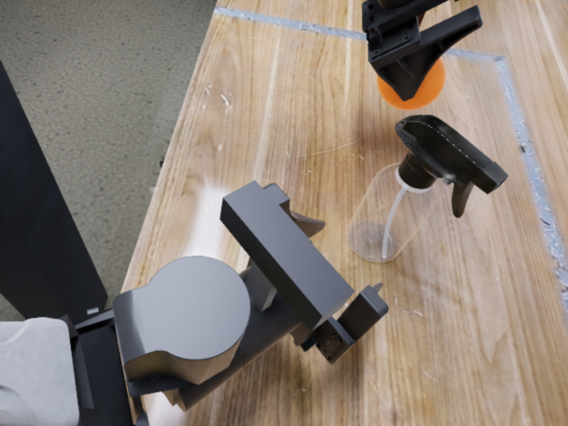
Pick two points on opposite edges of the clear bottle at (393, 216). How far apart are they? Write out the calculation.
Real size: about 5.8 cm
Edges: (362, 198), (416, 230)
Apparent size = sqrt((416 - 362)^2 + (230 - 198)^2) = 63 px
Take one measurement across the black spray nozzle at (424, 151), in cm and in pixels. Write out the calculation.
Real size: about 7.7 cm
Edges: (395, 128), (471, 189)
Apparent size = sqrt((471 - 395)^2 + (189 - 128)^2) = 97 px
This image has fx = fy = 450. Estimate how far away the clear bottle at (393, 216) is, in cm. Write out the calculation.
Depth = focal length * real size / apparent size = 450 * 5.8 / 63 = 41.4 cm
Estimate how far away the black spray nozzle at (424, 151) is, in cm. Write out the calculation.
Depth = focal length * real size / apparent size = 450 * 7.7 / 97 = 35.7 cm
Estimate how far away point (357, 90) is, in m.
0.63
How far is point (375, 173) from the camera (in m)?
0.55
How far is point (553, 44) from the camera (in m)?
0.73
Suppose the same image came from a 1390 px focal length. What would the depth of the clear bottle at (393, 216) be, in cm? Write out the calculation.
Depth = focal length * real size / apparent size = 1390 * 5.8 / 63 = 128.0 cm
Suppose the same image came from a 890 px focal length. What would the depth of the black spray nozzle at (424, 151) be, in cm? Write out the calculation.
Depth = focal length * real size / apparent size = 890 * 7.7 / 97 = 70.6 cm
